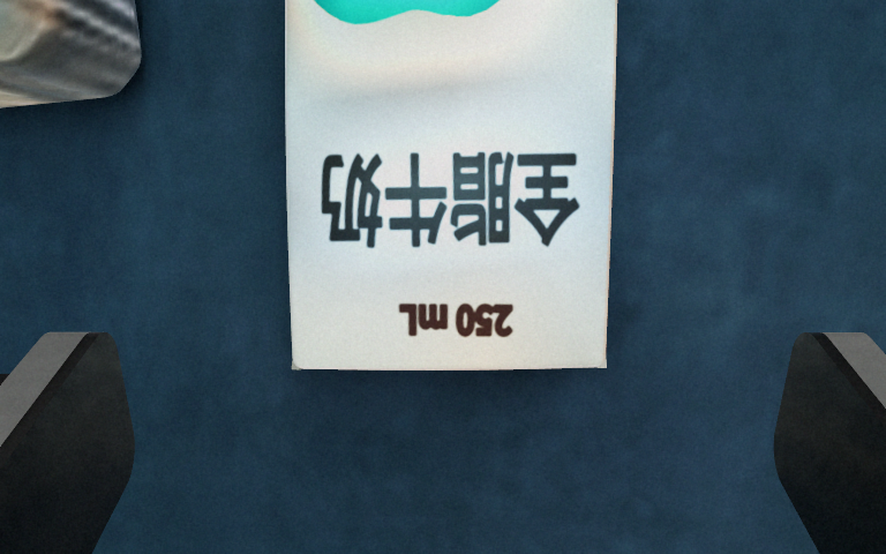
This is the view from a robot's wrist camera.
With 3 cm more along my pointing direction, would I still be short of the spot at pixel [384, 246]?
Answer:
yep
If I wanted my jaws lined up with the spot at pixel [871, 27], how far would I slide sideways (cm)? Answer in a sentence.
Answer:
I need to move sideways to line up with the spot at pixel [871, 27], and the move is 10.1 cm right.
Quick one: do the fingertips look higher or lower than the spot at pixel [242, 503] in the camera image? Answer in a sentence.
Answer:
The fingertips are higher in the camera image.
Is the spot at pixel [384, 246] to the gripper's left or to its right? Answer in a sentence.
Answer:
Relative to the gripper, the spot at pixel [384, 246] is on the left.
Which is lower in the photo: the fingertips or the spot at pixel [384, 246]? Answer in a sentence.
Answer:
The fingertips are lower in the photo.
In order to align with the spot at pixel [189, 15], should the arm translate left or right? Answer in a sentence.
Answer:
Compared with the jaws, the spot at pixel [189, 15] is off to the left.
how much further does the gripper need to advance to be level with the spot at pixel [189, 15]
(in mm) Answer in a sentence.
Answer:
Projected onto the approach axis, the distance from the fingertips to the spot at pixel [189, 15] comes to 113 mm.
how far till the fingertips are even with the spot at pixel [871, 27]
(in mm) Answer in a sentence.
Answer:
Along where the gripper points, the separation between its tips and the spot at pixel [871, 27] is 111 mm.
